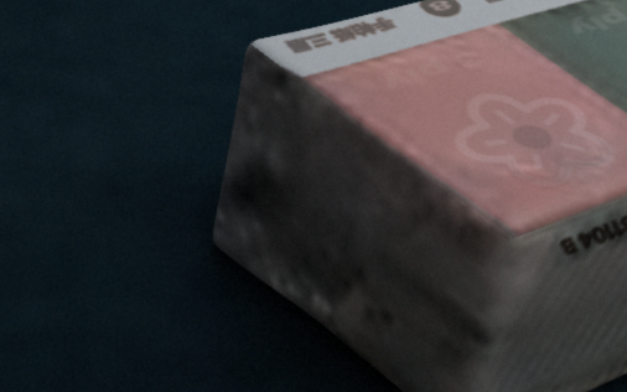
- Along the viewing direction, how far away is the spot at pixel (612, 374) in inches?
- Maybe 15.0 inches.
- i need the depth for the spot at pixel (265, 155)
Report lengths in inches.
- The camera is 15.0 inches from the spot at pixel (265, 155).
- Give me the depth of the spot at pixel (367, 25). Report lengths in inches.
- Looks like 15.4 inches.
- depth of the spot at pixel (476, 68)
Report lengths in inches.
- I'd say 15.1 inches.
- How far do you reckon the spot at pixel (232, 254) is from the spot at pixel (476, 68) in inches?
- Just about 2.4 inches.
- In three-dimensional space, how far apart are the spot at pixel (612, 374) and the spot at pixel (367, 25) in inches?
- I'd say 3.3 inches.
- What's the camera's distance to the spot at pixel (232, 254) in inches?
- Looks like 15.6 inches.
- How far back from the lens is the spot at pixel (511, 89) in inches?
- It's 15.0 inches away.
